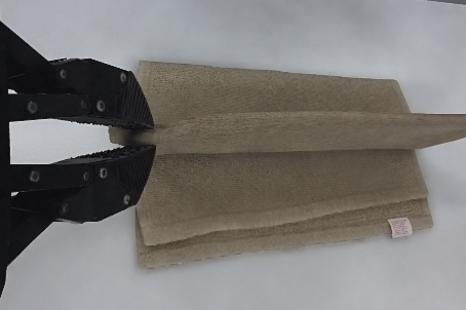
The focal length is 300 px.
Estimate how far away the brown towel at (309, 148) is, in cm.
34.0
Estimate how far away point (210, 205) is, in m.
0.294
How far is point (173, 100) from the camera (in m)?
0.308
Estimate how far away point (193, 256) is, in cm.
27.5
